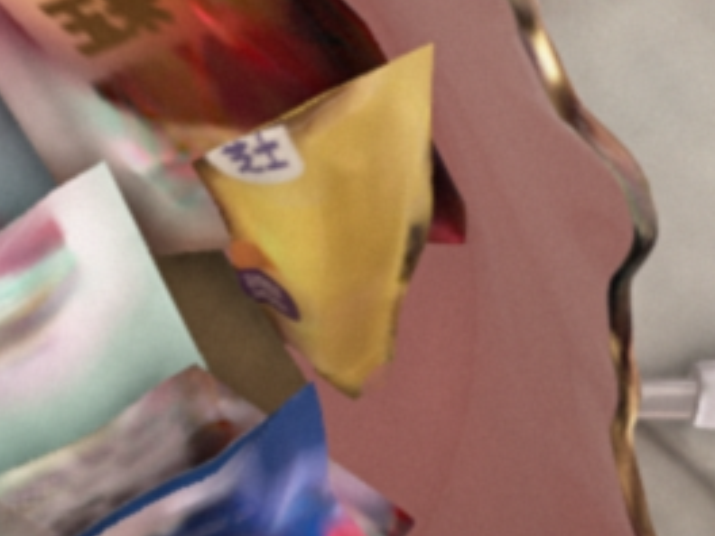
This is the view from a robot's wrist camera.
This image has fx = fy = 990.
- Tell me the distance between the camera and the spot at pixel (199, 494). (Unit: m)
- About 0.140 meters
- Tell me the distance between the camera and the yellow snack bag located at (337, 236). (Unit: m)
- About 0.148 meters
- Tell me the distance between the camera and the spot at pixel (702, 128). (Unit: m)
- About 0.184 meters
- Tell me the distance between the camera and the spot at pixel (369, 193). (Unit: m)
- About 0.146 meters
